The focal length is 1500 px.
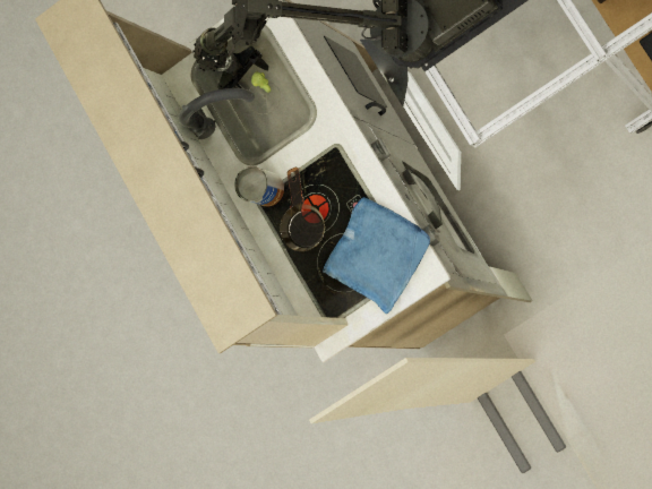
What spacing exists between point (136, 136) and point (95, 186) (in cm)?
131.2

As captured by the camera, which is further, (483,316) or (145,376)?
(145,376)

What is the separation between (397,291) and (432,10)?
0.496 metres

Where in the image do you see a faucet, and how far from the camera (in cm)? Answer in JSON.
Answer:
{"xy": [187, 116], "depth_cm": 268.4}

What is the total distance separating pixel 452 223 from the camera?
9.966 ft

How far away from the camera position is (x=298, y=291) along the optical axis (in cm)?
273.6

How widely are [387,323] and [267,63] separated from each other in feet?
1.796

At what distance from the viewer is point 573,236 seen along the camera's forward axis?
10.670 feet

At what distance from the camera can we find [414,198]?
2.813 m

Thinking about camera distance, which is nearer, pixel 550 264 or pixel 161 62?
pixel 161 62

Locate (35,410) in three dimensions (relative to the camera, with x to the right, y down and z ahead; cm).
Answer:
(-71.0, 40.5, 368.4)

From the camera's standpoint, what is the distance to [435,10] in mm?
2563

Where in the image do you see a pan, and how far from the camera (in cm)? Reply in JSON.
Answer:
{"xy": [300, 223], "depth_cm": 273.7}

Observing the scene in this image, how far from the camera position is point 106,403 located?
361.8 cm

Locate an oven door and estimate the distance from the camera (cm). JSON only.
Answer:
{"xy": [414, 182], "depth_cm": 283.4}

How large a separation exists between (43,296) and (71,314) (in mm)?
91

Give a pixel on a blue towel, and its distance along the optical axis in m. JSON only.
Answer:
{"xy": [376, 268], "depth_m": 2.672}

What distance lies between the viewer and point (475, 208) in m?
3.333

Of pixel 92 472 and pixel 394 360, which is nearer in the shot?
pixel 394 360

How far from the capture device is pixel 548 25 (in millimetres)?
3306

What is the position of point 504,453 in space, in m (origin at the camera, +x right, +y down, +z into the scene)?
(0.390, 0.457, 3.270)
